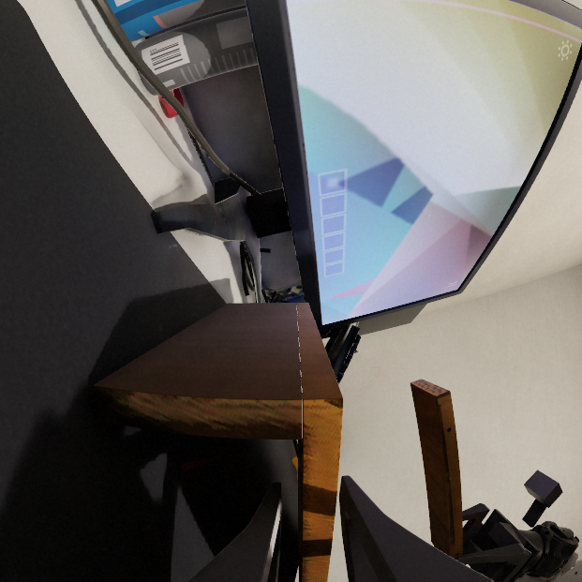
In this image, is the black cord located at (174, 103) over 0.073 m away from the camera?
[A] Yes [B] No
-> [A] Yes
In this image, is the brown wooden box located at (259, 385) over 0.05 m away from the camera?
[A] No [B] Yes
-> [B] Yes
In this image, is the brown wooden board located at (440, 410) over 0.3 m away from the camera?
[A] No [B] Yes
-> [A] No
In this image, is the spot at pixel (192, 378) over 0.2 m away from the camera?
[A] No [B] Yes
-> [A] No
